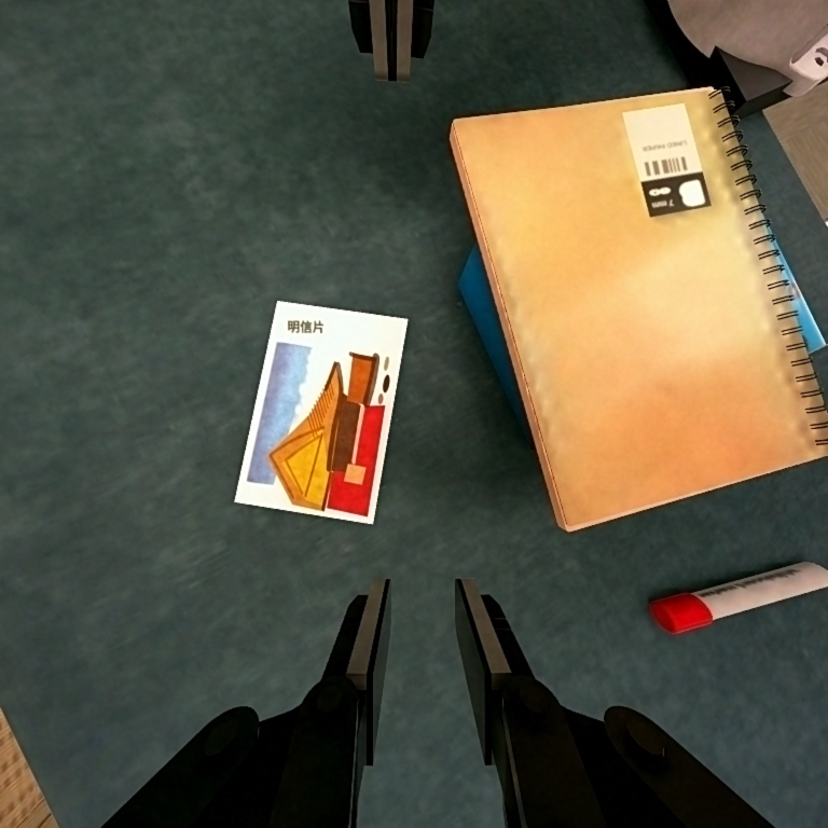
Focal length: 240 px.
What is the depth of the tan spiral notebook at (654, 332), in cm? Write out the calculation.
Real span ≈ 21.1 cm
Edges: (590, 103), (700, 493)
Apparent span = √((700 − 590)² + (493 − 103)²) = 405 px
Depth = focal length × real span / apparent span = 240 × 21.1 / 405 = 12.5 cm
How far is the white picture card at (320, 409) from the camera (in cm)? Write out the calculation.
Real span ≈ 14.5 cm
Edges: (303, 513), (338, 309)
Apparent span = √((338 − 303)² + (513 − 309)²) = 207 px
Depth = focal length × real span / apparent span = 240 × 14.5 / 207 = 16.8 cm
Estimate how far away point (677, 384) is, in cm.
12.2
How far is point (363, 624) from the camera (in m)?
0.072
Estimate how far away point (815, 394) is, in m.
0.124
